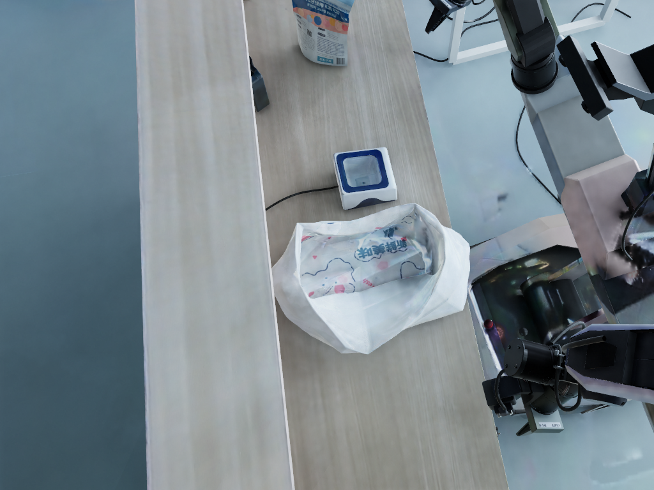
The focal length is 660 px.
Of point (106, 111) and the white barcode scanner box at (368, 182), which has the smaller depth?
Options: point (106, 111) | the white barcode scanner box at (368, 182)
the white barcode scanner box at (368, 182)
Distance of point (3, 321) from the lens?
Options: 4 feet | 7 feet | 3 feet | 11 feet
7 feet
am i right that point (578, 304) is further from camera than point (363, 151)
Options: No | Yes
Yes
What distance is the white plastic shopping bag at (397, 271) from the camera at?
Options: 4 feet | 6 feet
4 feet
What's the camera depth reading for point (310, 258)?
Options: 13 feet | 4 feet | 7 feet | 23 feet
4 feet
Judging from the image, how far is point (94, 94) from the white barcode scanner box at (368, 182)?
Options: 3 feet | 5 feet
5 feet
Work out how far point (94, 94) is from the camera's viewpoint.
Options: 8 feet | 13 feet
8 feet
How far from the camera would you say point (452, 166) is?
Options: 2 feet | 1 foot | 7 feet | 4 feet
7 feet
